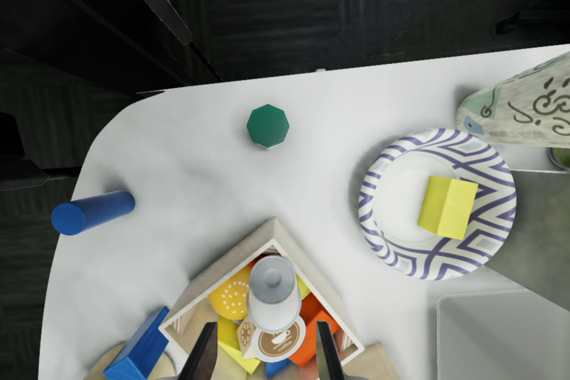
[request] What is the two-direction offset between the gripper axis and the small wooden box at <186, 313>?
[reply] Left: 8.2 centimeters; down: 4.2 centimeters.
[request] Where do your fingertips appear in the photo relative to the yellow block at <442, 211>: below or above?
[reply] Below.
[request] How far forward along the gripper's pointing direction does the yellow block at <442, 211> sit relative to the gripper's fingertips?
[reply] 8.4 centimeters.
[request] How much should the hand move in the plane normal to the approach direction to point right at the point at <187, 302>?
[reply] Left: 7.6 centimeters; down: 2.4 centimeters.
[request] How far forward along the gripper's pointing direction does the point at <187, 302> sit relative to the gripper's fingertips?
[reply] 6.5 centimeters.
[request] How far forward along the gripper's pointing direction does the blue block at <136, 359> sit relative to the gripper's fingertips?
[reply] 7.0 centimeters.
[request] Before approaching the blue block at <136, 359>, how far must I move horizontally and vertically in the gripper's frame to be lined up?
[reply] Left: 12.5 centimeters; down: 7.9 centimeters.
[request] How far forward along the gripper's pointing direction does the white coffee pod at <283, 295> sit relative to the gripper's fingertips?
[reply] 3.2 centimeters.
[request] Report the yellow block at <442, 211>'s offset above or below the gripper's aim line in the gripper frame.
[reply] Up: 5.4 centimeters.
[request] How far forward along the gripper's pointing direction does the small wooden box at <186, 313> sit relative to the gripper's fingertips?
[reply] 7.6 centimeters.
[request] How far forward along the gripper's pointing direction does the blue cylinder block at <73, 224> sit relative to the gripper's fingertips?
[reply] 5.4 centimeters.
